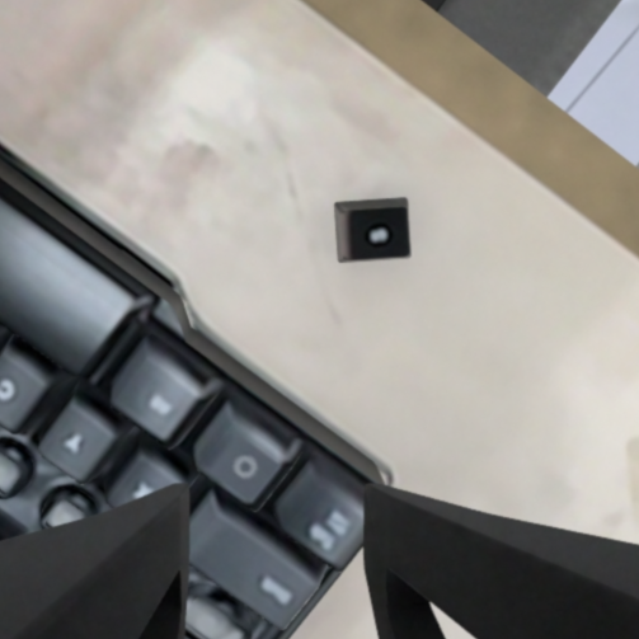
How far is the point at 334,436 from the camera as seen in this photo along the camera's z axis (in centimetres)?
16.3

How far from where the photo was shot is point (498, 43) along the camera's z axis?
54.2 centimetres

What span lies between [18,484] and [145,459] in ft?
0.107

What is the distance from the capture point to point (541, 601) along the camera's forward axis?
0.053 m

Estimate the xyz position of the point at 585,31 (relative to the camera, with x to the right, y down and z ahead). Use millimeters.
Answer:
(238, -266, 555)

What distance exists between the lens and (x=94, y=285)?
0.130 meters

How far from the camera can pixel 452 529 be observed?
6.8 cm

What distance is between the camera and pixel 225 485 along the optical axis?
0.142 m

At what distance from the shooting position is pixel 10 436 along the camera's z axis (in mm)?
141

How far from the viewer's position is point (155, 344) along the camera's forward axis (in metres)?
0.138

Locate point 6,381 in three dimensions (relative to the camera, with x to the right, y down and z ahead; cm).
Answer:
(-7.1, 1.4, 13.1)

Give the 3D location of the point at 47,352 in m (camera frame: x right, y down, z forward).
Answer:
(-0.061, 0.007, 0.130)

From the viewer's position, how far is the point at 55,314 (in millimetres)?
128
